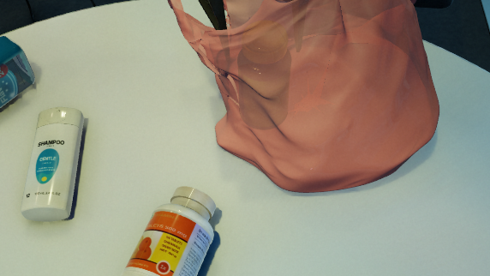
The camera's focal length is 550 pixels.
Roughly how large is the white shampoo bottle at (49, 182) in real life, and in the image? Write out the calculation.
Physical size ≈ 10.1 cm
Endpoints: (43, 221), (60, 123)
Apparent size = √((60 - 43)² + (221 - 123)²) = 99 px
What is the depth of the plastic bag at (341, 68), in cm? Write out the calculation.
Physical size ≈ 18.2 cm
Endpoints: (217, 84), (427, 57)
Apparent size = √((427 - 217)² + (84 - 57)²) = 212 px
Distance from the camera = focal length · physical size / apparent size = 550 · 18.2 / 212 = 47.2 cm
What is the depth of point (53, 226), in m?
0.520
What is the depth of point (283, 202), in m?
0.510
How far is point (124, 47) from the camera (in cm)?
65.4
